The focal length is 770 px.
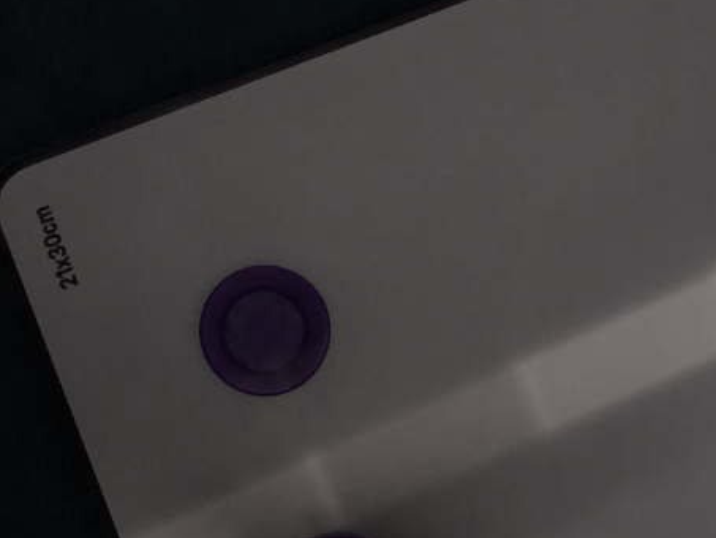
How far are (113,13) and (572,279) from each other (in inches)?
5.03

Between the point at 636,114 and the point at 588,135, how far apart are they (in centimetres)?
1.2

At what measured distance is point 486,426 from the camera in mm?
183

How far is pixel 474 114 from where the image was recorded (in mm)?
182

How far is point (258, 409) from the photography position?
0.598 ft

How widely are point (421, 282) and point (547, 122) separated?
0.048m

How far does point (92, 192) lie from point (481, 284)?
9.4 cm

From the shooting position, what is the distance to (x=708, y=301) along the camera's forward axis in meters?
0.183

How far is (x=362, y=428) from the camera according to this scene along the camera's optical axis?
0.183m

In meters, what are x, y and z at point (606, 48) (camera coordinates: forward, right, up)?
(0.182, 0.059, 0.052)

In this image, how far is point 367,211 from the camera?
182mm

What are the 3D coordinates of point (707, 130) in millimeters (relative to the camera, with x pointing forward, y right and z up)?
(183, 82, 33)

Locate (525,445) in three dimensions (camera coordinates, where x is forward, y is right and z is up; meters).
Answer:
(0.183, 0.040, -0.042)

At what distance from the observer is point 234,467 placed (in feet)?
0.598

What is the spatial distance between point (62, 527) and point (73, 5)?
127mm

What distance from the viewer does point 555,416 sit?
0.600ft

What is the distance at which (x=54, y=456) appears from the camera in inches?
7.40

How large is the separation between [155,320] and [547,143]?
10.1 cm
